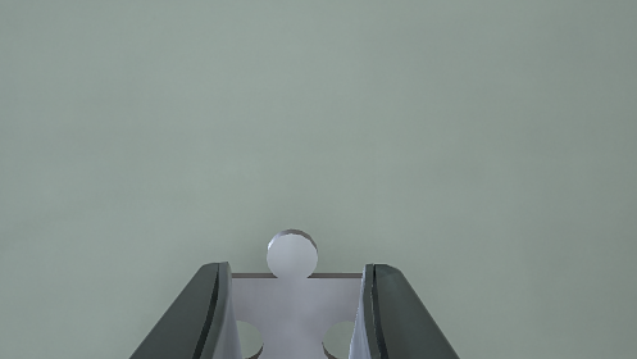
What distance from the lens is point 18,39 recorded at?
0.15 m

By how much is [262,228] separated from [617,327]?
66mm

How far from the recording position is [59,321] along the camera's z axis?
15.3 cm

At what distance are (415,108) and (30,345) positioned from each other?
81 mm

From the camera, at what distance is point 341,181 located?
6.08 inches

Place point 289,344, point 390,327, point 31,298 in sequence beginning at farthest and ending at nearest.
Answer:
point 31,298
point 289,344
point 390,327

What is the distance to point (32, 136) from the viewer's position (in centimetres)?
15.3

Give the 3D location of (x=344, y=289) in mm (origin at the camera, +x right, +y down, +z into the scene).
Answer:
(3, 13, 104)

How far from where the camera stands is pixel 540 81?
156mm

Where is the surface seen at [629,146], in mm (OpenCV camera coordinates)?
(56, -6, 156)

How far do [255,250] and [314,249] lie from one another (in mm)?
53

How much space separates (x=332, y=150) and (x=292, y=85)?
1.4 cm

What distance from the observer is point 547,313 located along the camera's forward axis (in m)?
0.15

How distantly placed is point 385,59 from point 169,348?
88mm

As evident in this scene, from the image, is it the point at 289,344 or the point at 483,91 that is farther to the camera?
the point at 483,91

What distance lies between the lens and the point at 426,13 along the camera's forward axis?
155 mm

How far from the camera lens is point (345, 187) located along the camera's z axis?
0.15 m

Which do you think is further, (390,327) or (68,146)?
(68,146)

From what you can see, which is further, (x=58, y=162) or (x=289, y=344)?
(x=58, y=162)

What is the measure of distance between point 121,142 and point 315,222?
0.04 meters

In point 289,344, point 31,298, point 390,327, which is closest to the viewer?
point 390,327

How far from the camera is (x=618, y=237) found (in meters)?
0.16

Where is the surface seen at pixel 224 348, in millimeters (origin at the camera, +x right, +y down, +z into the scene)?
(-10, 17, 87)
